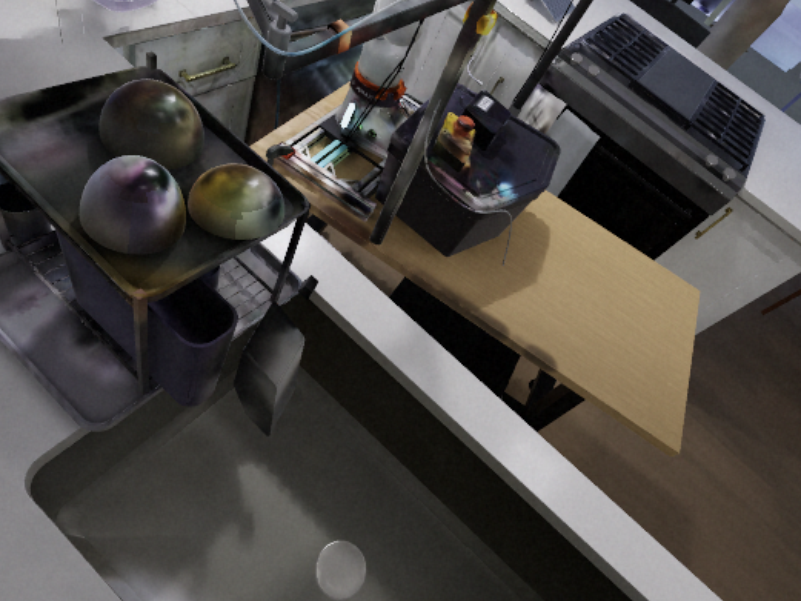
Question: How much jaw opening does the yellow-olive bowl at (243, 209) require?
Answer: 100 mm

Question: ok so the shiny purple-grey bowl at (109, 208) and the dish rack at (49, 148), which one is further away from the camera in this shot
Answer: the dish rack

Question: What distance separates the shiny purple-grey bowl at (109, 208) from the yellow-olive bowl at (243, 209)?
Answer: 122 mm

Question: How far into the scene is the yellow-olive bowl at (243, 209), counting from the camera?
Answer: 530 mm

